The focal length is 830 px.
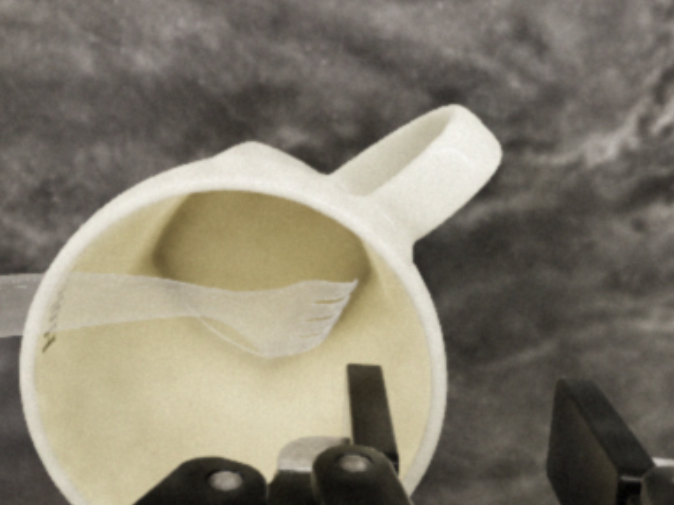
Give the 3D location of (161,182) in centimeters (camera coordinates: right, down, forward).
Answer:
(-3.7, -1.5, 17.1)

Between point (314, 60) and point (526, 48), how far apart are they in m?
0.07

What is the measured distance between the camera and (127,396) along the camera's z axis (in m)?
0.23

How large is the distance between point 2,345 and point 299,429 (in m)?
0.12

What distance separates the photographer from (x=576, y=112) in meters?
0.28

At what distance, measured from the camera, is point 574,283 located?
29.2 centimetres

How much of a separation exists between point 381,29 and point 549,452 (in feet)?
0.50

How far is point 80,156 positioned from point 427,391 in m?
0.15

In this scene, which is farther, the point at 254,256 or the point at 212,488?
the point at 254,256

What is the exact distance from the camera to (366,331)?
10.12 inches

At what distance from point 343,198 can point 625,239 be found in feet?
0.48

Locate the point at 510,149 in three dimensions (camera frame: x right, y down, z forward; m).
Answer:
(0.058, -0.035, 0.279)

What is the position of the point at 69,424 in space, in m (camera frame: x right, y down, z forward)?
(-0.064, 0.041, 0.198)

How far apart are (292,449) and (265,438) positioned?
0.360 feet

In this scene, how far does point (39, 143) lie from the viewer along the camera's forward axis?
274 millimetres

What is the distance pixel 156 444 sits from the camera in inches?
8.76

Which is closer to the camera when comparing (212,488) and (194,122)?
(212,488)

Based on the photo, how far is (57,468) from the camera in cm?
18.5

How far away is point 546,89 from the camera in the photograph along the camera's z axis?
274 mm

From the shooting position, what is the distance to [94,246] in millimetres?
195
